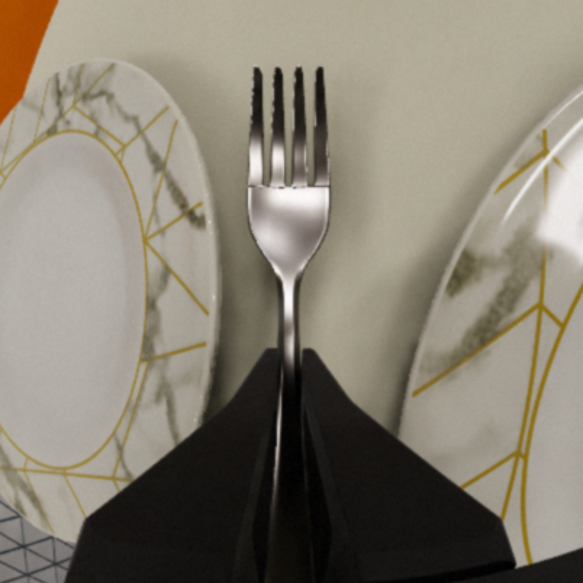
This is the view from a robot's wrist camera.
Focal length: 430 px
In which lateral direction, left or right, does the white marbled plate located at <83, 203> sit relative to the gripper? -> Going by the photo, left.
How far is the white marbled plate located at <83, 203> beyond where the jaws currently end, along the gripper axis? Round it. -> 4 in ahead.
